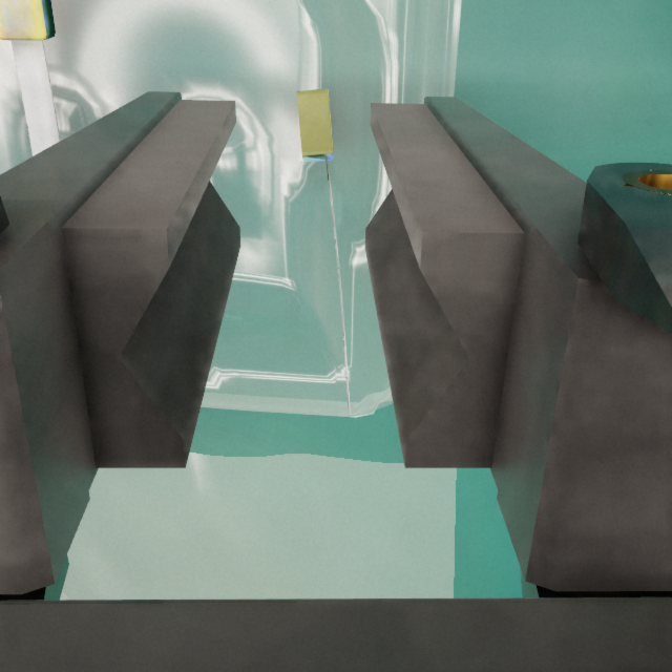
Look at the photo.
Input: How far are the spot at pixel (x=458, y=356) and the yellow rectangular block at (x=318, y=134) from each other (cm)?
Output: 8
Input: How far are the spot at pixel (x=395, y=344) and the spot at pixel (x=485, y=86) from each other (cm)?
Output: 9
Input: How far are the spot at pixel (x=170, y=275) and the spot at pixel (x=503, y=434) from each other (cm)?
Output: 4
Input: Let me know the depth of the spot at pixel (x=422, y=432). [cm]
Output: 6
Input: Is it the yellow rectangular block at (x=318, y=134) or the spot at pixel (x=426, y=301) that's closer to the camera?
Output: spot at pixel (x=426, y=301)
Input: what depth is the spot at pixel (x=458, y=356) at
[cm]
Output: 6
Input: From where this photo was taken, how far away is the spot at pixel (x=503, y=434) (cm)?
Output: 6
